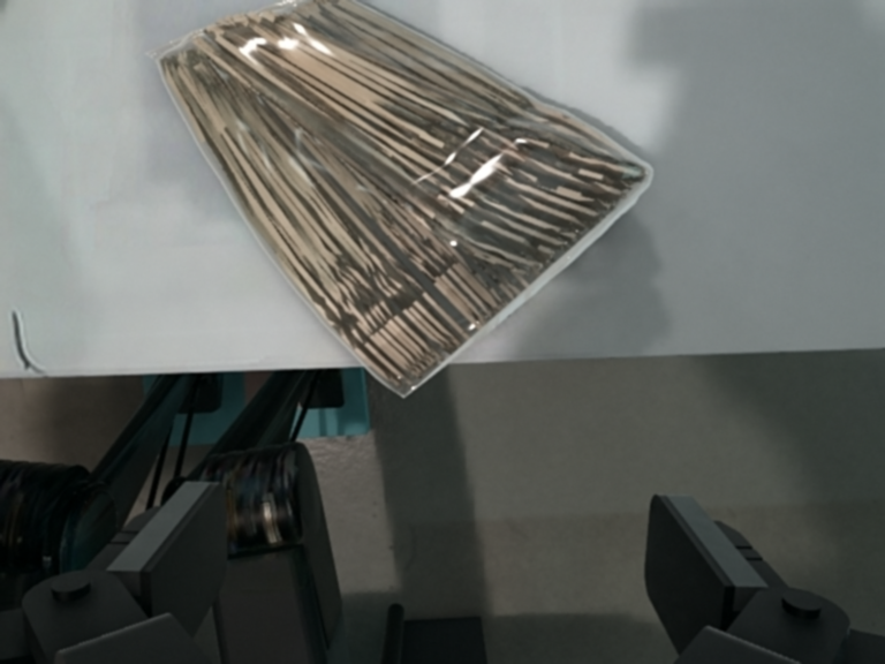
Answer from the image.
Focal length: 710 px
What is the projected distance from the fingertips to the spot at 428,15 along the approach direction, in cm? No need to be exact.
25 cm

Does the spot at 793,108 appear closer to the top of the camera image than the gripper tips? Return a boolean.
true

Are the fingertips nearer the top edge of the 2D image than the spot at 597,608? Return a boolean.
true

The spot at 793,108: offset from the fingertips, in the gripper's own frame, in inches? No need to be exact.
right 7 in, up 4 in, forward 10 in

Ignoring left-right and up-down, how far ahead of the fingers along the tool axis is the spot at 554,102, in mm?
241 mm

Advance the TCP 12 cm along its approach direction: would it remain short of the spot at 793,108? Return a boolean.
true

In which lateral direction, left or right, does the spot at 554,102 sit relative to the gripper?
right

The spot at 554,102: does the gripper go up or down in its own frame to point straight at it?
up

